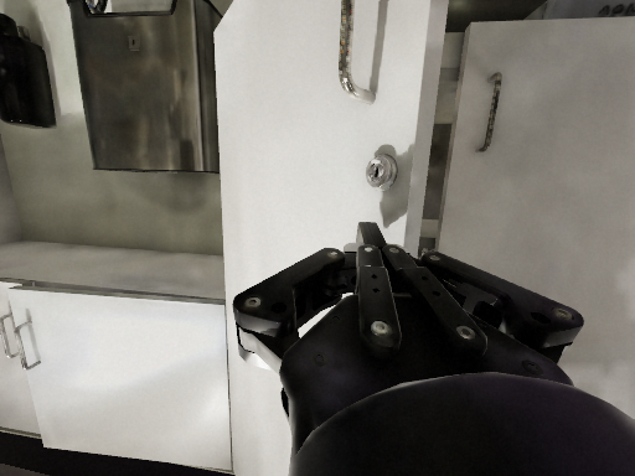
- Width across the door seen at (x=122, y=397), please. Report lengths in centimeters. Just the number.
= 49.2
